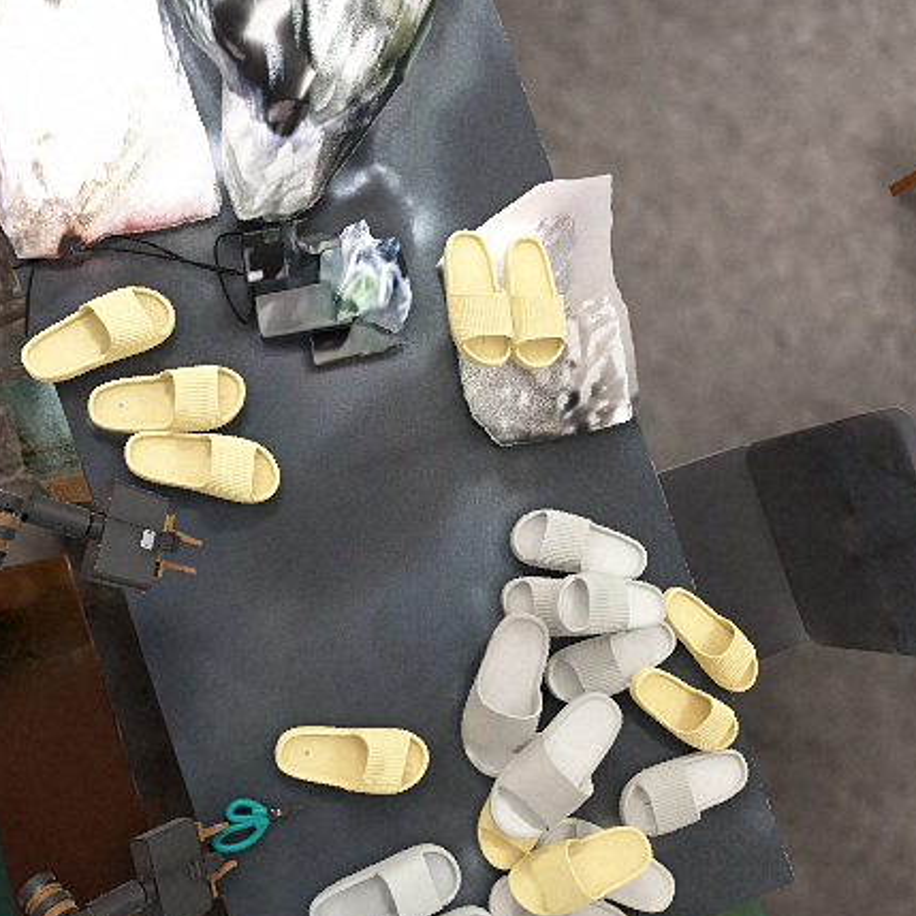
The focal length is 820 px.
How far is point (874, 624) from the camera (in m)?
1.659
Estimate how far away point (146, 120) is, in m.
1.396
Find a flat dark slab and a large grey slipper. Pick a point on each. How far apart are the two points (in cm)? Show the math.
Flat dark slab: pixel (383, 338), depth ~ 144.5 cm
Large grey slipper: pixel (566, 771), depth ~ 137.3 cm
Offset across the image ~ 80.2 cm
Depth offset = 144.5 - 137.3 = 7.2 cm
Distance = sqrt(offset across the image**2 + depth offset**2) = sqrt(80.2**2 + 7.2**2) = 80.5 cm
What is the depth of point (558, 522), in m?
1.422
